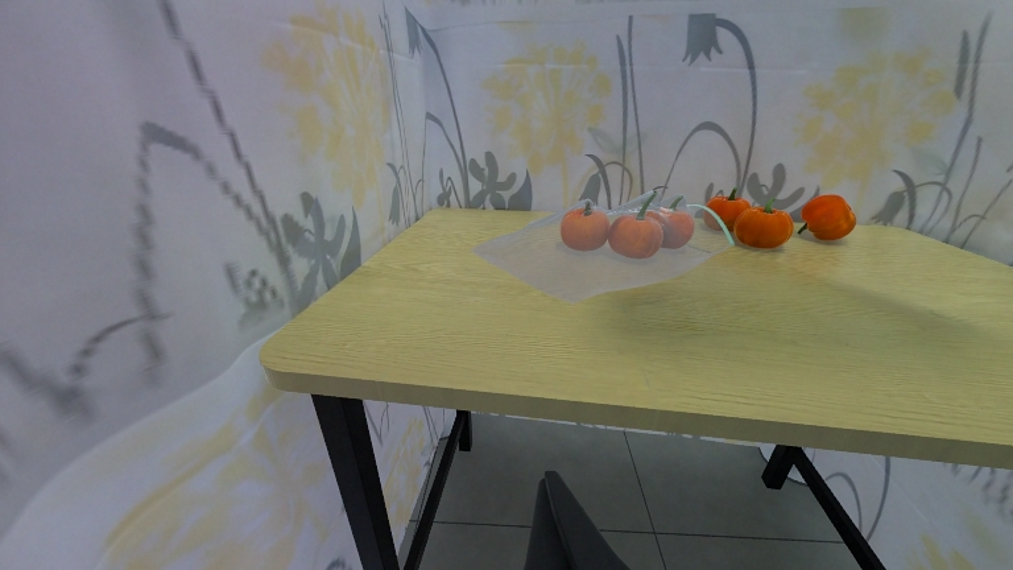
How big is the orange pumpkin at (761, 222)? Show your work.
Physical size: about 7.8 cm
Opposite edges: (753, 207), (774, 247)
Apparent size = sqrt((774 - 753)^2 + (247 - 207)^2) = 45 px
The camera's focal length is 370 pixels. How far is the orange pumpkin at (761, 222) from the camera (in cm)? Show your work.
Distance = focal length * physical size / apparent size = 370 * 7.8 / 45 = 64.1 cm
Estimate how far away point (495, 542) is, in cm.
89.4
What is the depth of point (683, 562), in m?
0.86
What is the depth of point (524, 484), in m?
1.03
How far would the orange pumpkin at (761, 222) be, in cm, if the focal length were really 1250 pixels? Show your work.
Distance = focal length * physical size / apparent size = 1250 * 7.8 / 45 = 216.7 cm
